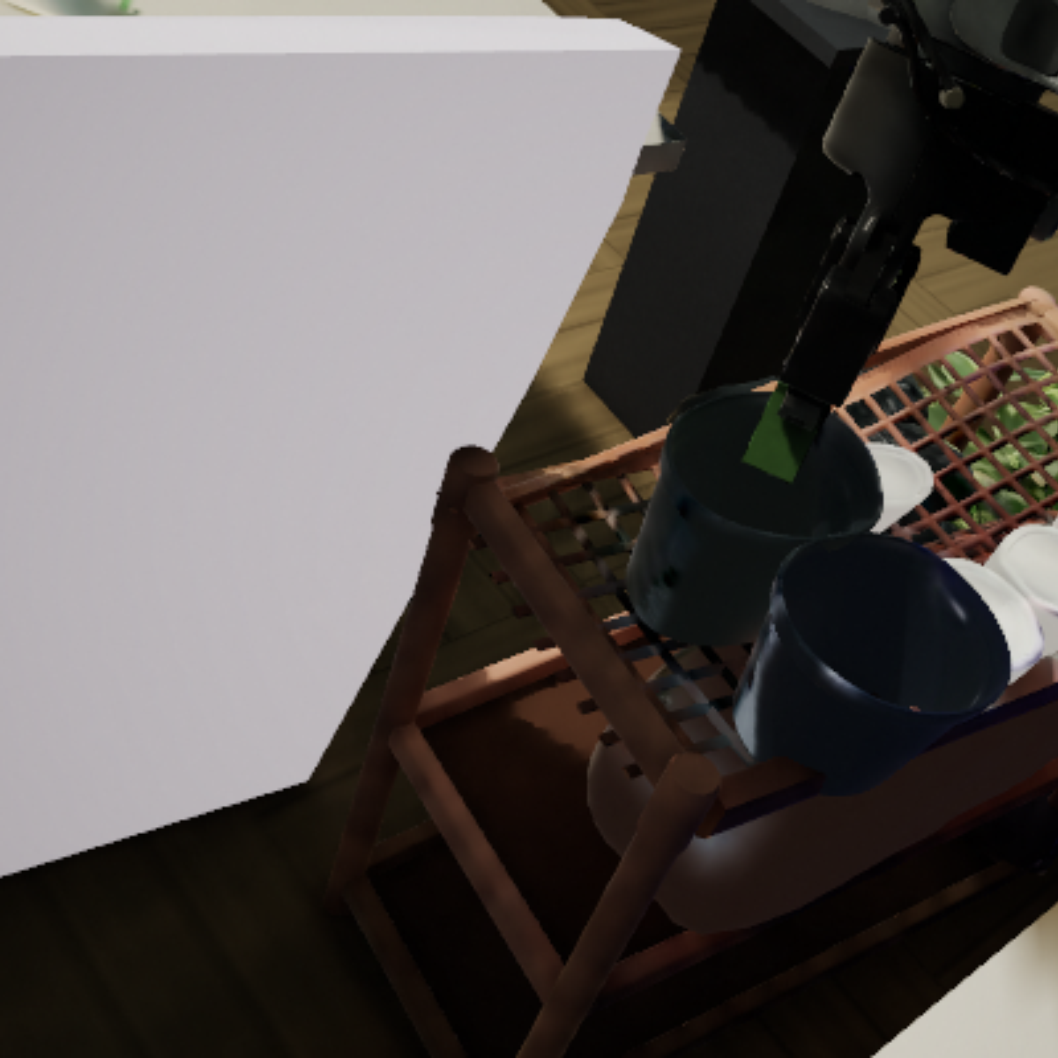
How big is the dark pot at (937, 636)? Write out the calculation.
Real size ≈ 10.7 cm
Edges: (741, 735), (963, 576)
Size in the image = sqrt((963 - 741)^2 + (735 - 576)^2) = 273 px
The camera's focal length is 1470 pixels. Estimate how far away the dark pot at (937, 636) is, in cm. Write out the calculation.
Distance from the camera = focal length * real size / size in the image = 1470 * 10.7 / 273 = 57.6 cm
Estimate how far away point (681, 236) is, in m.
1.087
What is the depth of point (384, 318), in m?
0.497
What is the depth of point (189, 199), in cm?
40.3
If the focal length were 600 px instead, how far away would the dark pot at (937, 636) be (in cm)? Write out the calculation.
Distance from the camera = focal length * real size / size in the image = 600 * 10.7 / 273 = 23.5 cm
